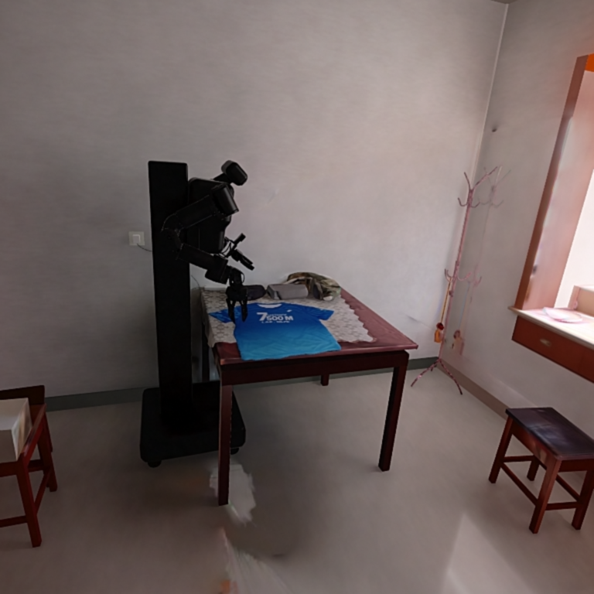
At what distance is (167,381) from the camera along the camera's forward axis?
223.3 centimetres

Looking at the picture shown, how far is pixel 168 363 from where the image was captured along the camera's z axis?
2.201 metres

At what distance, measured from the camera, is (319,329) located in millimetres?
2136

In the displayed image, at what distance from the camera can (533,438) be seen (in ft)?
6.522

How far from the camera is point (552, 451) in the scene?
185.4 centimetres

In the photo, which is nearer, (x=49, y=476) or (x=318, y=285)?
(x=49, y=476)

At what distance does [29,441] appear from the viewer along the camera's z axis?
64.85 inches

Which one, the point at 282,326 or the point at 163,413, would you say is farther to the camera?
the point at 163,413

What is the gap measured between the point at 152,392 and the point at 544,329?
98.72 inches

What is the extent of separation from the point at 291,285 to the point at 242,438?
3.294ft

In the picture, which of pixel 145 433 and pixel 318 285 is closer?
pixel 145 433

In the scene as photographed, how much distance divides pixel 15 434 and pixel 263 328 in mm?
1121

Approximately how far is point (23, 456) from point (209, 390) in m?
1.119

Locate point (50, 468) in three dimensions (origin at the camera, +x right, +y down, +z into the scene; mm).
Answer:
(-1209, 841, 1966)

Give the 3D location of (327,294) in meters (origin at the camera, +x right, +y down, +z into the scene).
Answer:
(0.196, -0.017, 2.570)

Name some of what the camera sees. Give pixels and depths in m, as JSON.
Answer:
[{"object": "dark wooden stool", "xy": [554, 431], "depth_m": 1.990}, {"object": "wooden seat", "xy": [10, 470], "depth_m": 1.605}, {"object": "white box", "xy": [24, 421], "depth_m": 1.636}, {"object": "crumpled bag", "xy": [322, 289], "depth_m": 2.613}]

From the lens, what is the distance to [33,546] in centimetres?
173.4

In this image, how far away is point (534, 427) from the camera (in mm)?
2016
